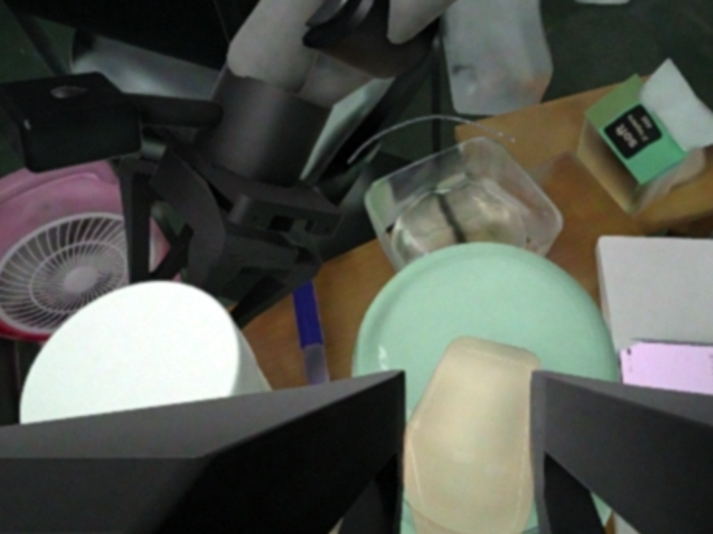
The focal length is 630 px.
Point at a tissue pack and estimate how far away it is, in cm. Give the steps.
Position in the image: (671, 124)
Endpoints: (610, 93), (678, 171)
Size in pixels = √((678 - 610)² + (171 - 93)²) = 103 px
True size ≈ 11.5 cm
Distance from the camera = focal length · true size / size in pixels = 630 · 11.5 / 103 = 70.3 cm
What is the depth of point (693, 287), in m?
0.42
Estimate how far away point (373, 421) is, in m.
0.07
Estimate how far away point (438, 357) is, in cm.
13.7
